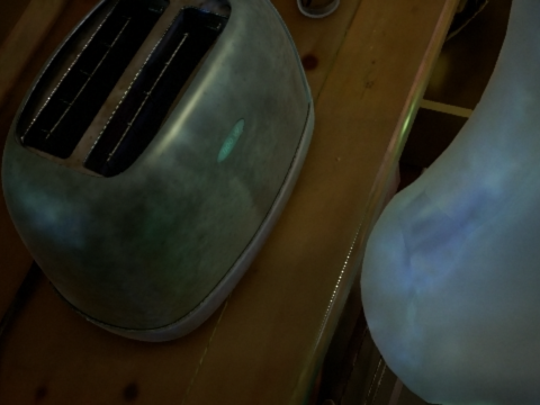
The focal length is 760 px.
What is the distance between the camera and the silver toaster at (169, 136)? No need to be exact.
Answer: approximately 19 inches
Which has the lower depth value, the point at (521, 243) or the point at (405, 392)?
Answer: the point at (521, 243)
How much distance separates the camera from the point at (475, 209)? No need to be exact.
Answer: approximately 11 inches
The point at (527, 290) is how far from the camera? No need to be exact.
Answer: approximately 11 inches
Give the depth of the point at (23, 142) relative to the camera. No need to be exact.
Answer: approximately 20 inches
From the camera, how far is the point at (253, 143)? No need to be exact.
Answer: approximately 22 inches
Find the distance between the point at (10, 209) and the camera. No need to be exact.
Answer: approximately 20 inches
